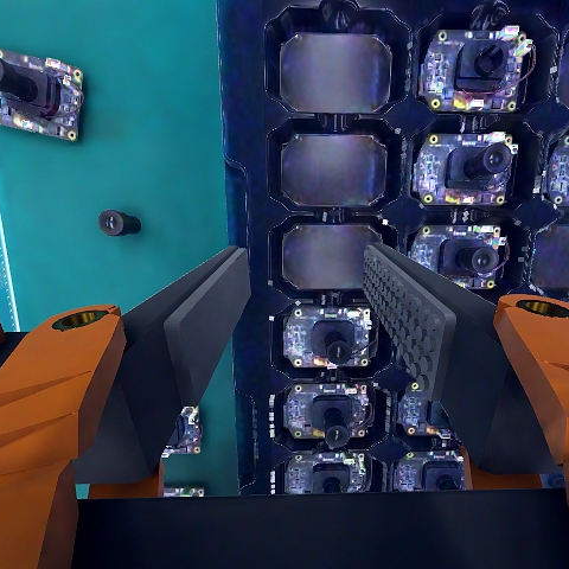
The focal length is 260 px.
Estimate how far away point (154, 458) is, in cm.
4.4
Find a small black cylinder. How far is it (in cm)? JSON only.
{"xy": [117, 223], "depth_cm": 14.6}
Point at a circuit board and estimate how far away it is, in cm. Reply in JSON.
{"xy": [14, 102], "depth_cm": 14.6}
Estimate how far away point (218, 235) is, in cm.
16.7
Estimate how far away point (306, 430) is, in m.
0.175
